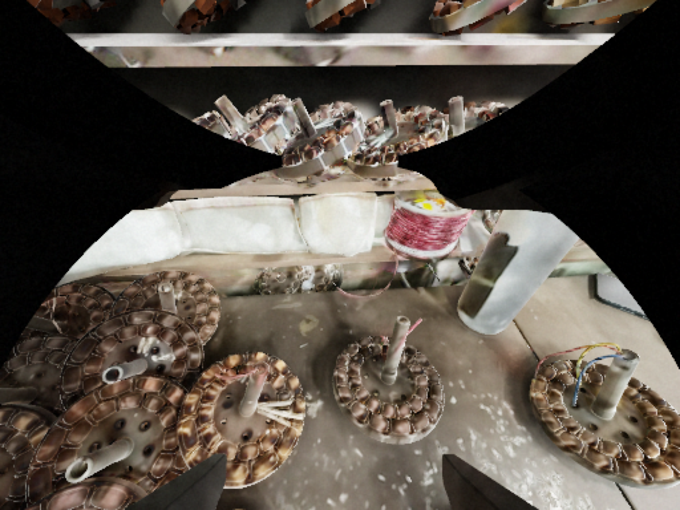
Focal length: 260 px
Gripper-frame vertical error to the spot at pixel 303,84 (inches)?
13.4 in up
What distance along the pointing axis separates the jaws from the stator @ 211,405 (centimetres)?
20.0 cm
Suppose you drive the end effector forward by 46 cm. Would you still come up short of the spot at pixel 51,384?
no
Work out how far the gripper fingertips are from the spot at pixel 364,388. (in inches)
9.0 in
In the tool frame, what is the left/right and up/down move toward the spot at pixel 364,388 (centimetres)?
3.1 cm right / 5.9 cm down
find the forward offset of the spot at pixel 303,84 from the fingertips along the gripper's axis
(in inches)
9.1 in
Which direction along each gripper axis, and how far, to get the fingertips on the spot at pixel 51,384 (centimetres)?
35.5 cm left / 6.0 cm down / 23.2 cm forward
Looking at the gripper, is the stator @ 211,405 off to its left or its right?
left
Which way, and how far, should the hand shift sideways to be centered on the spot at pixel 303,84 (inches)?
1.9 in left
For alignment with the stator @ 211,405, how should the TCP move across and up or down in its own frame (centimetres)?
14.0 cm left / 7.0 cm down
